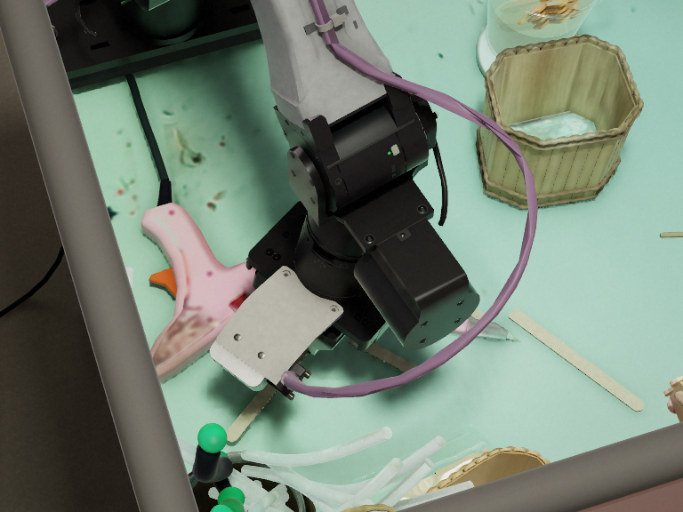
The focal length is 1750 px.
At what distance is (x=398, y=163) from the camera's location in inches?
40.82

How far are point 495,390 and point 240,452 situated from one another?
0.773 feet

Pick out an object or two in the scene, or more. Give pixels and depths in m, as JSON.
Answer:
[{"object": "glue gun cable", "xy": [147, 126], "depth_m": 1.333}, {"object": "popsicle stick box", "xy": [556, 123], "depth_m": 1.355}]

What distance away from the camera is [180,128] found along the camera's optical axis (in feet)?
4.424

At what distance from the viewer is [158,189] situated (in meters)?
1.328

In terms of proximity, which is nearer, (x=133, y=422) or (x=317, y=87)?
(x=133, y=422)

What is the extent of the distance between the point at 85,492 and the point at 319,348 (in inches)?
33.68

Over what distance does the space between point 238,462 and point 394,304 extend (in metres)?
0.156

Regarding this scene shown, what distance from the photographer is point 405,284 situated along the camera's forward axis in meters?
1.046

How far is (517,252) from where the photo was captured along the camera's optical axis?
1.317 metres

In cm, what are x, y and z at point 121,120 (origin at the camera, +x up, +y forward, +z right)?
(10.4, 135.0, -16.9)

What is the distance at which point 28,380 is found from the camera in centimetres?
204.1

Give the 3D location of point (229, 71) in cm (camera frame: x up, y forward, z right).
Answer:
(14.4, 136.9, -8.8)

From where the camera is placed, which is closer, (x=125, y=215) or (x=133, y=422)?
(x=133, y=422)

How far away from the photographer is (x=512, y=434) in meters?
1.262

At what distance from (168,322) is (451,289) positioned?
30.8cm

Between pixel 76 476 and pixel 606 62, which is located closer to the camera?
pixel 606 62

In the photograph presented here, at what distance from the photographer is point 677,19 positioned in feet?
4.594
